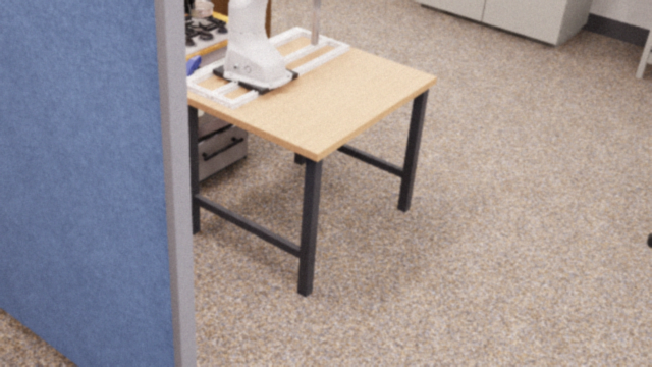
**What's the camera's distance to the silver metal pot at (201, 6)? Use a full sentence.**
The silver metal pot at (201, 6) has a depth from the camera of 2.67 m.

**Tell me which of the point at (143, 130) and the point at (252, 83) is more distant from the lens. Use a full sentence.**
In terms of distance to the camera, between the point at (143, 130) and the point at (252, 83) the larger belongs to the point at (252, 83).

**Quick one: depth of the point at (331, 229)? Use a full sentence.**
As far as I can tell, the point at (331, 229) is 2.63 m from the camera.

**camera to the point at (114, 149) longer than camera to the point at (52, 191)? (Y/N)**
N

**How far off is the point at (91, 159) from whoever took this picture? Use a full sentence.**
The point at (91, 159) sits 1.54 m from the camera.

**How far away does the point at (107, 359) sit from the point where this was shot? Use a full sentence.**
The point at (107, 359) lies at roughly 1.87 m from the camera.

**How far is the silver metal pot at (201, 6) away from the point at (114, 149)? Reply in plain English.**
Straight-line distance, the silver metal pot at (201, 6) to the point at (114, 149): 1.33 m.

